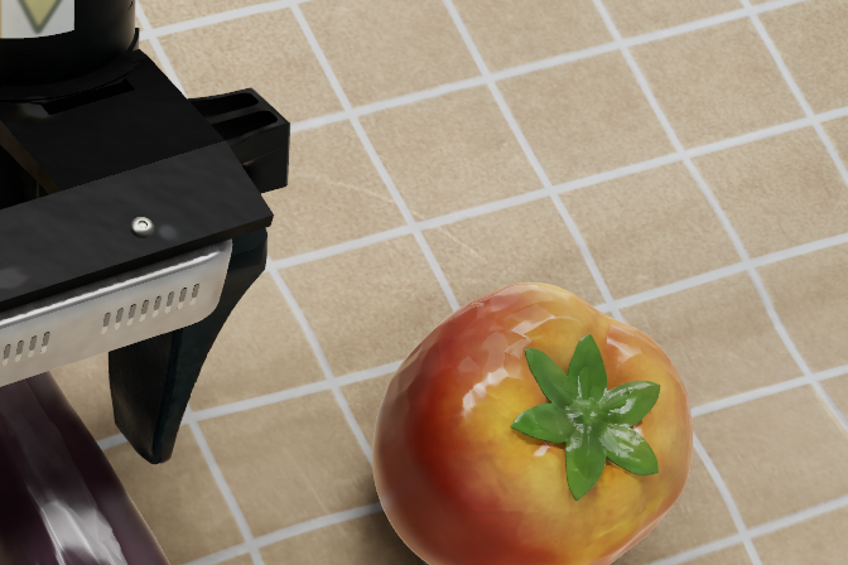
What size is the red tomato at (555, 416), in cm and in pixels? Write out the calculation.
Physical size ≈ 8.3 cm
Edges: (417, 554), (641, 331)
Size in the image = sqrt((641 - 417)^2 + (554 - 331)^2) = 316 px
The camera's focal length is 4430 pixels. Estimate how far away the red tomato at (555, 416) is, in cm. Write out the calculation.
Distance = focal length * physical size / size in the image = 4430 * 8.3 / 316 = 116.4 cm
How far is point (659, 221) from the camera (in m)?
1.262
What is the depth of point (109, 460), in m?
1.164
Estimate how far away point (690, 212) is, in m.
1.266
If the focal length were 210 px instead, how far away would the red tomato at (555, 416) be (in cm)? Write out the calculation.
Distance = focal length * physical size / size in the image = 210 * 8.3 / 316 = 5.5 cm
